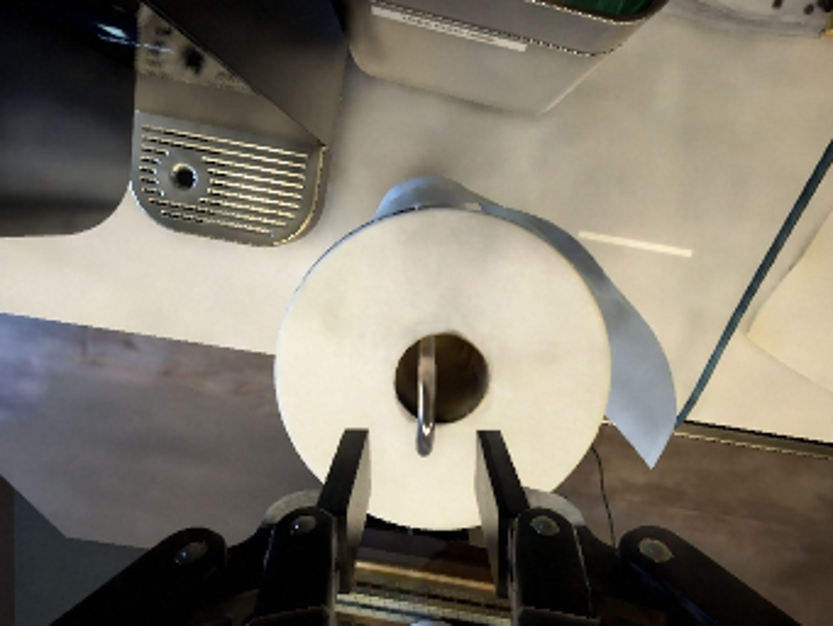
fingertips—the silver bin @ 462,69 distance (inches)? 14.1 in
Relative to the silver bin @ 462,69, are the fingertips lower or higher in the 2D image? lower
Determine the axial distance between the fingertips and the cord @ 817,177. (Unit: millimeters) 245 mm
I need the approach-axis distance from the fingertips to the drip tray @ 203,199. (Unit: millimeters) 326 mm
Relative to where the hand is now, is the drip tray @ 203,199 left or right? left
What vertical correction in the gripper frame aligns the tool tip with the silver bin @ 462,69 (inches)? 8.4 in up
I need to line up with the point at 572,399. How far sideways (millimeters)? 64 mm to the right
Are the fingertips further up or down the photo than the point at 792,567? up
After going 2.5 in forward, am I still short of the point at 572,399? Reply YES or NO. NO
